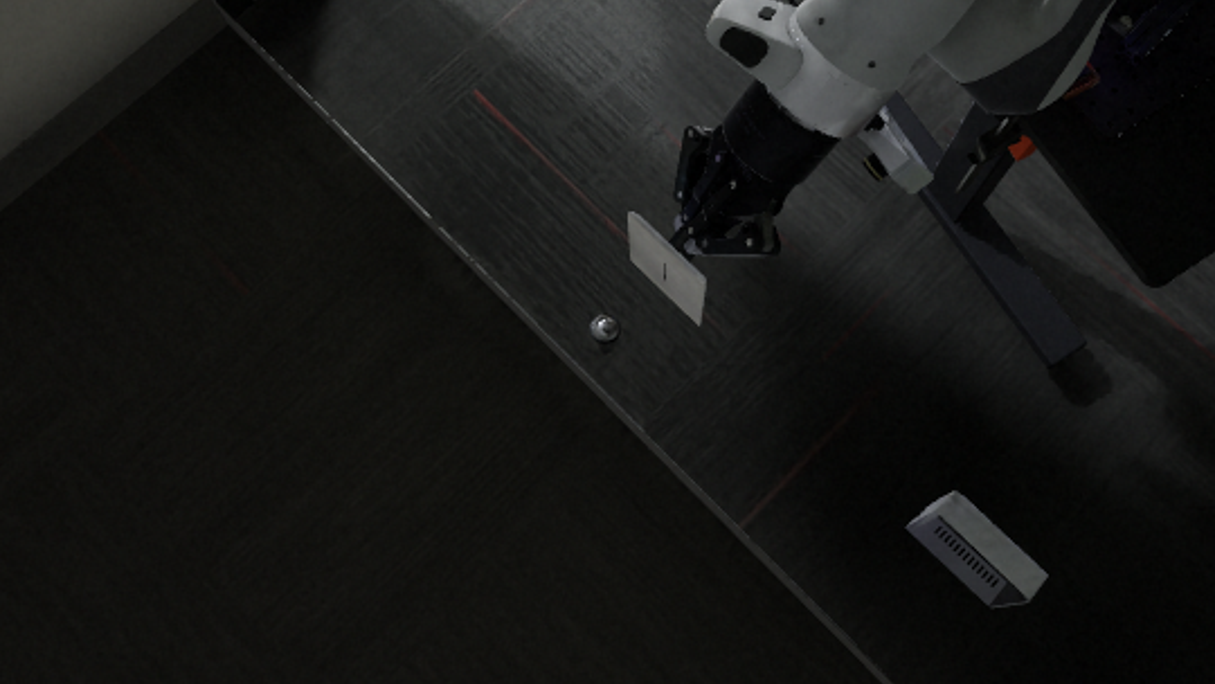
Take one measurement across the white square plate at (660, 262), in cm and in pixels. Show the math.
Physical size ≈ 8.0 cm
Opposite edges: (628, 231), (703, 303)
Apparent size = √((703 - 628)² + (303 - 231)²) = 104 px
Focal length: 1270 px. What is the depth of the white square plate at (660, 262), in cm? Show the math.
Distance = focal length × physical size / apparent size = 1270 × 8.0 / 104 = 97.7 cm
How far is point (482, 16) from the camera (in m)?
2.229
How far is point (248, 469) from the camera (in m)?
1.979
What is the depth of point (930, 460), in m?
1.962
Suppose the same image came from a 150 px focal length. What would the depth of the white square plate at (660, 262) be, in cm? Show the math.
Distance = focal length × physical size / apparent size = 150 × 8.0 / 104 = 11.5 cm
